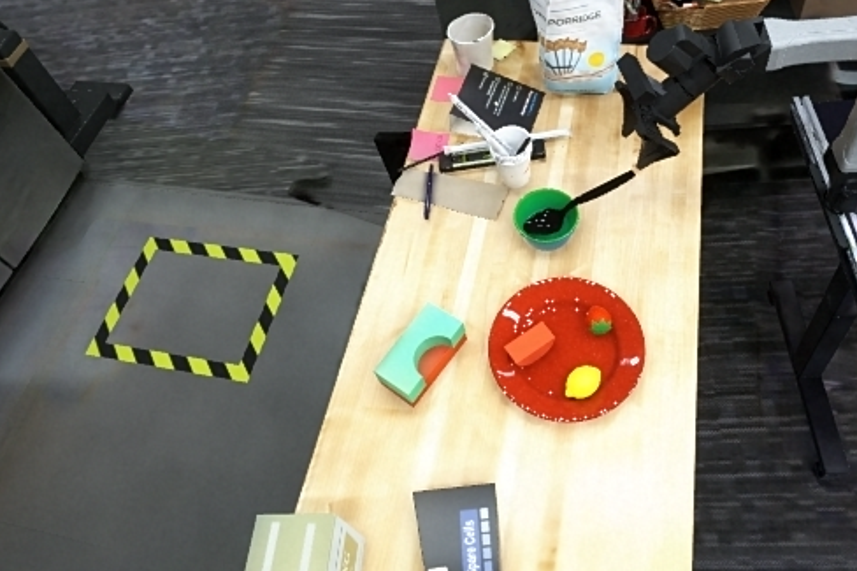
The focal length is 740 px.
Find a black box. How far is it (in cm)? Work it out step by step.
Position in the image: (450, 566)
Endpoints: (423, 558), (502, 550)
Apparent size = √((502 - 423)² + (558 - 550)²) = 79 px
Physical size ≈ 11.2 cm
Depth = focal length · physical size / apparent size = 740 · 11.2 / 79 = 104.9 cm
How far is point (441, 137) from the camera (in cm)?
157.1
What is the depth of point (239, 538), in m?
2.080
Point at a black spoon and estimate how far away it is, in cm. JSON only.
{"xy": [541, 220], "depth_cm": 138.4}
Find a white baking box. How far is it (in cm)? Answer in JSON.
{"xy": [316, 549], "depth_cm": 96.5}
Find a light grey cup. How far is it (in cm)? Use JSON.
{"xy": [471, 32], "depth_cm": 165.9}
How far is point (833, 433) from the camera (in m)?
1.940
